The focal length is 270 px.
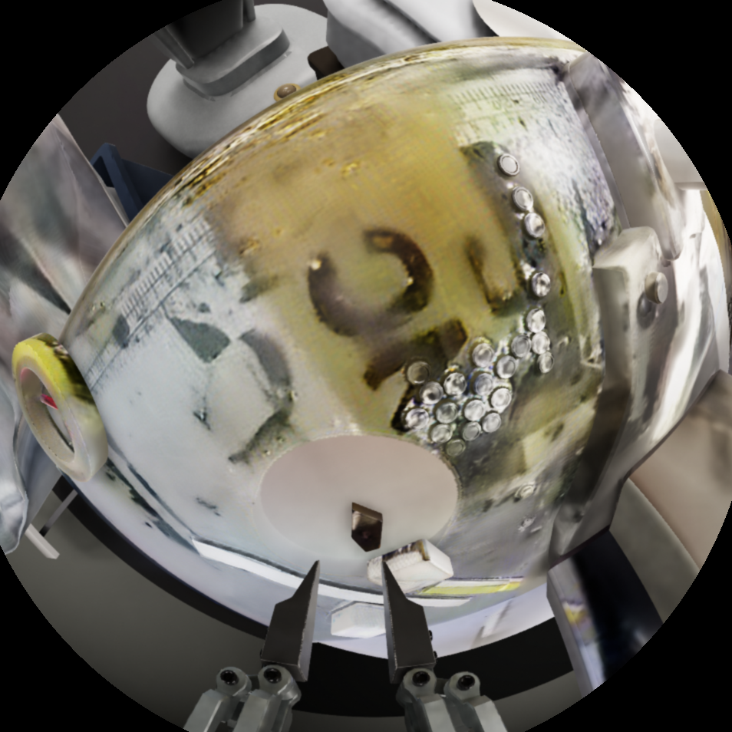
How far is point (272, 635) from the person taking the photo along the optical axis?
54 mm

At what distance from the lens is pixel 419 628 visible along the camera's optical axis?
61mm

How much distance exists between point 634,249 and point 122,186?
636mm

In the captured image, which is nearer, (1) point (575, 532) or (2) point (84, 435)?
(2) point (84, 435)

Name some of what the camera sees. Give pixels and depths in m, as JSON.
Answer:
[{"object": "small white block", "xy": [350, 625], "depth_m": 0.177}, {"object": "tape roll", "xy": [91, 446], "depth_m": 0.105}, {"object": "long white strip", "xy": [262, 568], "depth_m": 0.163}]

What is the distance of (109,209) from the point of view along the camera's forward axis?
0.130m

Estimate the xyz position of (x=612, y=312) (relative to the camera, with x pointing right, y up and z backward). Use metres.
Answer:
(0.119, 0.027, -0.092)

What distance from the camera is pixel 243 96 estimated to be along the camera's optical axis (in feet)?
1.173

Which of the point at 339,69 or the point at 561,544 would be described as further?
the point at 339,69

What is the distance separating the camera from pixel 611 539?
129 millimetres

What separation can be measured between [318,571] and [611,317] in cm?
18.5

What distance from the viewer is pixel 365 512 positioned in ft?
0.440

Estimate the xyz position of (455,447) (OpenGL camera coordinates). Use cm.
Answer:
(4.3, -3.9, -12.3)

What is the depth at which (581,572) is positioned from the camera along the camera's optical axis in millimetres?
126

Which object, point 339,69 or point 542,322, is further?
point 339,69

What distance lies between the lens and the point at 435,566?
0.142 metres

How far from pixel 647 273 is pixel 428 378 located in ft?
0.394

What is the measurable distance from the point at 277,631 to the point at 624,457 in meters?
0.206
